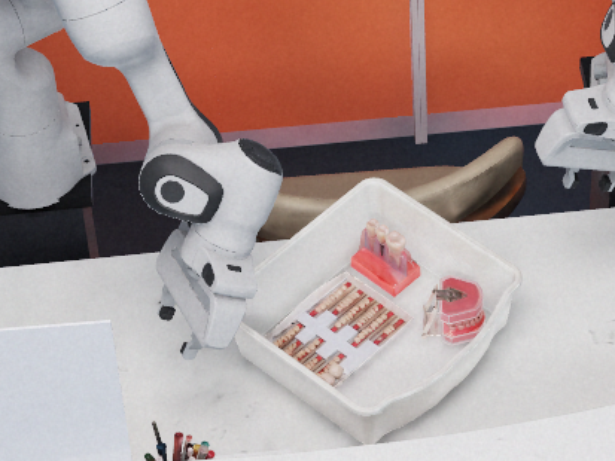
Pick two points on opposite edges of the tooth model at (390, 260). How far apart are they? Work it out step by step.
Physical size ~ 10.0 cm
Edges: (360, 239), (416, 279)
Apparent size = sqrt((416 - 360)**2 + (279 - 239)**2) = 69 px
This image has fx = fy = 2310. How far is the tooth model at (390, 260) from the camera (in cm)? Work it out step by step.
Depth = focal length * physical size / apparent size = 2310 * 10.0 / 69 = 334.8 cm
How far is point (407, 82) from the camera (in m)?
4.531
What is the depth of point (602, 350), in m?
3.306
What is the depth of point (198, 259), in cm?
304.1
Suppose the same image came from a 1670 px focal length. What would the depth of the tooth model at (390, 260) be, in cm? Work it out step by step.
Depth = focal length * physical size / apparent size = 1670 * 10.0 / 69 = 242.0 cm
